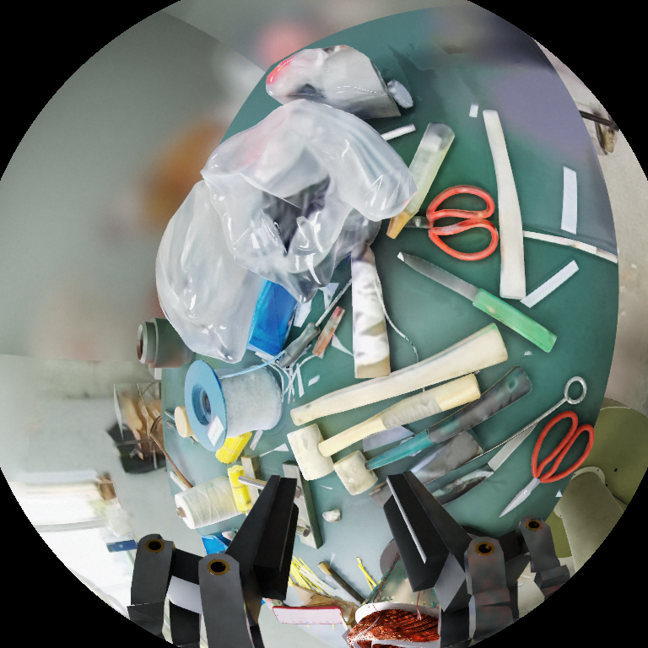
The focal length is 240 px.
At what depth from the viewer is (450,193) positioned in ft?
0.901

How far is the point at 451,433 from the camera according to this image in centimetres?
24.1

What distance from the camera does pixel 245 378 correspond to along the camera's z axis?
407 mm

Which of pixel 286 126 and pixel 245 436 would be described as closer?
pixel 286 126

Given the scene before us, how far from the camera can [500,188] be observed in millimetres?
222

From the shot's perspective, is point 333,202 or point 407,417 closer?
point 333,202

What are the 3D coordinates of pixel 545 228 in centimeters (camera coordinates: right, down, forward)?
(28.4, -12.3, 20.4)

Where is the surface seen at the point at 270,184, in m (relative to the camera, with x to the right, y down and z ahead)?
(-0.049, -0.127, 0.193)

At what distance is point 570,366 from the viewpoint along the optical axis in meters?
0.180

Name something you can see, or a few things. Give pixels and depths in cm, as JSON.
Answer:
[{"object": "long cream bar", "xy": [481, 352], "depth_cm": 23.2}, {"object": "white thread cone", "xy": [215, 494], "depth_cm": 45.4}]

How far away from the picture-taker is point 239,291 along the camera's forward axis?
1.072 ft

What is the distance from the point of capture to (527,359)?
0.217 m

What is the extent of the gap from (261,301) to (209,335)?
90mm

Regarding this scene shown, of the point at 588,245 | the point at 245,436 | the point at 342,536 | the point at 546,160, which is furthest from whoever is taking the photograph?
the point at 245,436

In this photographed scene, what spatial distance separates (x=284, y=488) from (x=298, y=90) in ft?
1.724

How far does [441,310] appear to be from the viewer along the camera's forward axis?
289 mm

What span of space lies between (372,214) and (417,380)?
0.195 meters

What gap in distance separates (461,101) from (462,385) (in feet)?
1.566
